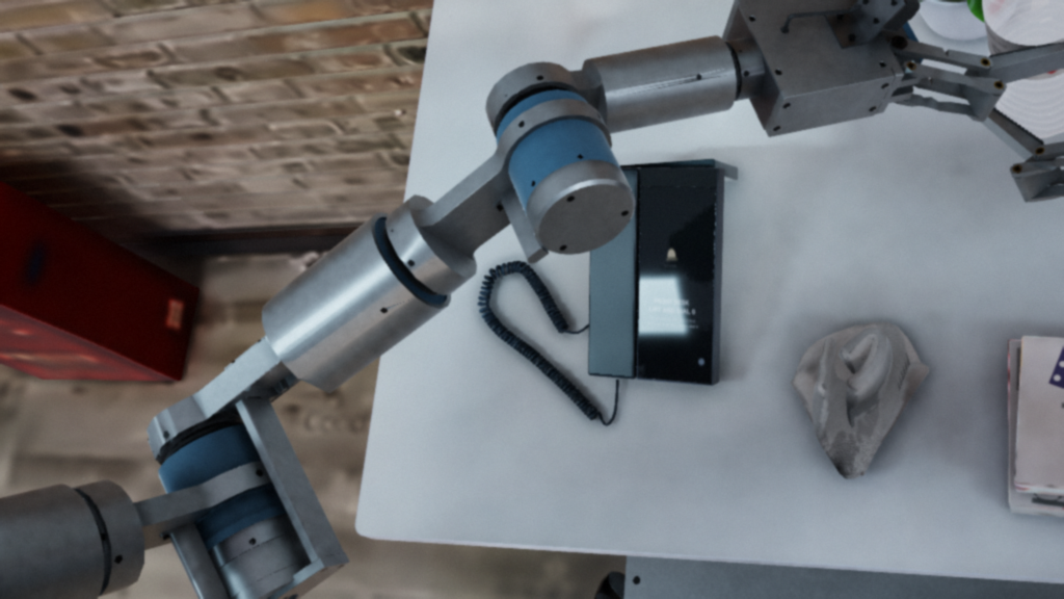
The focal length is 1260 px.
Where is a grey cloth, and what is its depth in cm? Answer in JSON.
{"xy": [859, 375], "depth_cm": 101.0}
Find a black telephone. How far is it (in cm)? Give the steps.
Position in the image: (688, 322)
Endpoints: (678, 161), (694, 384)
Apparent size = sqrt((694 - 678)^2 + (384 - 161)^2) = 224 px
Physical size ≈ 19.6 cm
Distance from the camera = focal length * physical size / apparent size = 1260 * 19.6 / 224 = 110.2 cm
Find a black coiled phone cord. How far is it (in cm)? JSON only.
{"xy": [511, 338], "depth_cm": 121.2}
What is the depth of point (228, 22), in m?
1.55
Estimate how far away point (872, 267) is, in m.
1.11
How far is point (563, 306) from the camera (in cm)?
121.6
